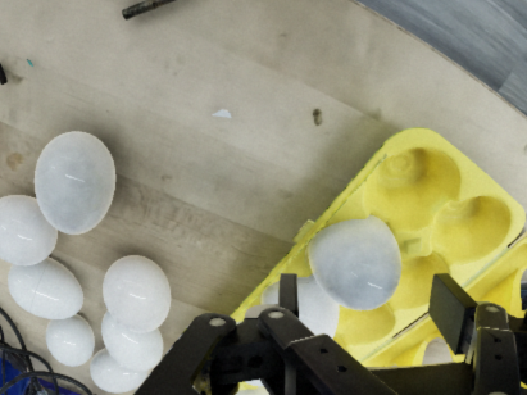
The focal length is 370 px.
(1) Before the grasp: does the white egg near 362,248 fit within a 20 mm grip aperture? (yes/no)
Solution: No
(2) How far off is the white egg near 362,248 from whoever took this picture (millimetres)?
Solution: ~160 mm
